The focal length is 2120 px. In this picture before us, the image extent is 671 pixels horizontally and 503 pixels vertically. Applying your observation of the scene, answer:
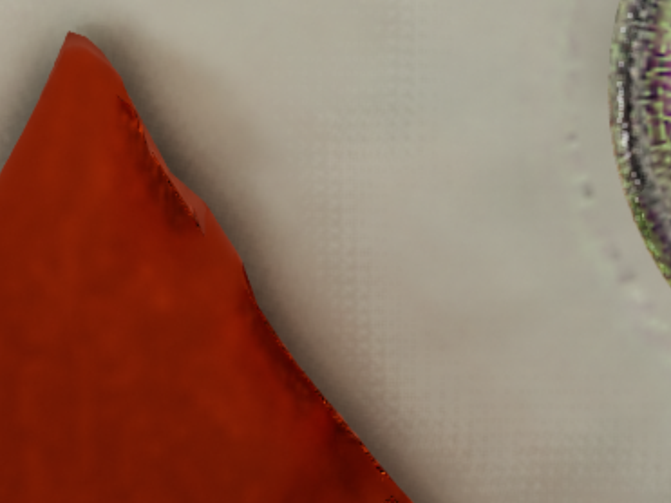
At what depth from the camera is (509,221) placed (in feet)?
0.679

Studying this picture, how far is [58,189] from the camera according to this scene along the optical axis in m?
0.184

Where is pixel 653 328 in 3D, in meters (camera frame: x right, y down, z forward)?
(0.031, 0.008, 0.209)

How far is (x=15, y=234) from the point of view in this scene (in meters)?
0.185

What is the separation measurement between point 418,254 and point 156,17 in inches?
1.34

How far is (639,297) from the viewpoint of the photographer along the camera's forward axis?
0.683 ft

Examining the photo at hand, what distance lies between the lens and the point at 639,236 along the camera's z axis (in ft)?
0.682

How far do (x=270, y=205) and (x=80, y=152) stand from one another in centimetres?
2.7

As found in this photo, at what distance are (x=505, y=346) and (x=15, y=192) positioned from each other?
0.052m

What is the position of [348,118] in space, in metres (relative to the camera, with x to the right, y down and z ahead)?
(0.001, -0.013, 0.205)

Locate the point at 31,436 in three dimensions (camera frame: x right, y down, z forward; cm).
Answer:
(-2.7, 1.6, 18.4)

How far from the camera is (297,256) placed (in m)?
0.206

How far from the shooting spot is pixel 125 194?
18.5 cm

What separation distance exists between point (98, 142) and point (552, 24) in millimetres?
48

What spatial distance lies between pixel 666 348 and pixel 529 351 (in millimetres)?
13

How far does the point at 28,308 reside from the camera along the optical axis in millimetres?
183

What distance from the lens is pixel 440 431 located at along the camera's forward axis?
0.682ft
